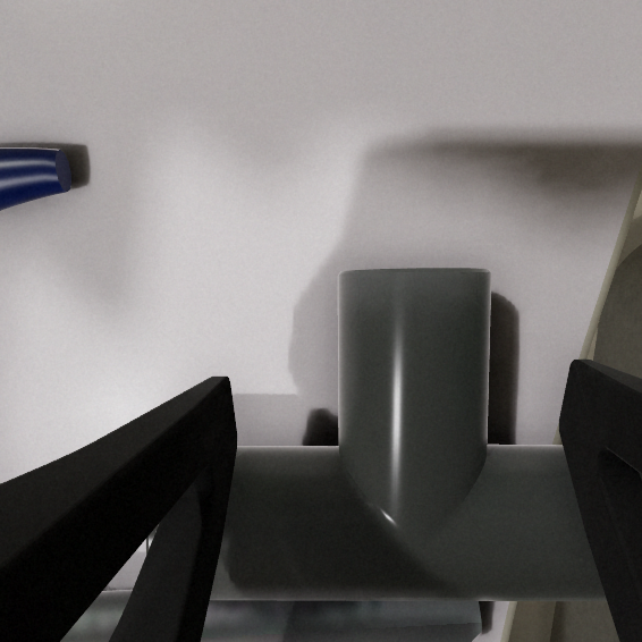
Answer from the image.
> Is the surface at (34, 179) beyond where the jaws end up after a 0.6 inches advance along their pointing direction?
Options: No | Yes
Yes
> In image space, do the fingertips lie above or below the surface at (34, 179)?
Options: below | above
below
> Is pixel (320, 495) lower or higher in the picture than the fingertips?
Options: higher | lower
lower
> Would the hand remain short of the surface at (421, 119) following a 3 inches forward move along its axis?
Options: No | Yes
No
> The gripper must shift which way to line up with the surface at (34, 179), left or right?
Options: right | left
left
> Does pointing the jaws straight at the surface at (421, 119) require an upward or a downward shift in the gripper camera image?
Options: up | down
up
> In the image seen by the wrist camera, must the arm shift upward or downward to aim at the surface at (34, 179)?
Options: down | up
up
